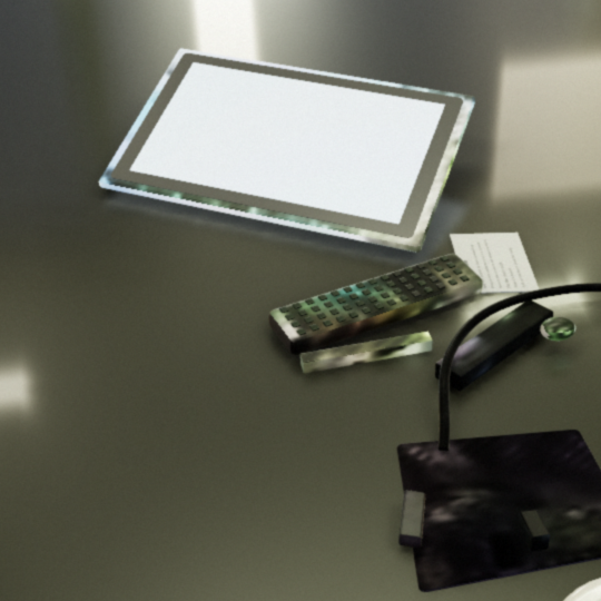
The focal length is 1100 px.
Between the dark adapter seen at <479, 350> and pixel <66, 94>, the nearer to the camera turns out to be the dark adapter seen at <479, 350>.
In camera coordinates, the tablet seen at <265, 116> has a depth of 997 millimetres.
Of pixel <567, 356> and pixel <94, 247>, the one sitting further away is pixel <94, 247>.
Depth comparison of pixel <426, 81> and pixel <492, 366>: the farther is pixel <426, 81>.
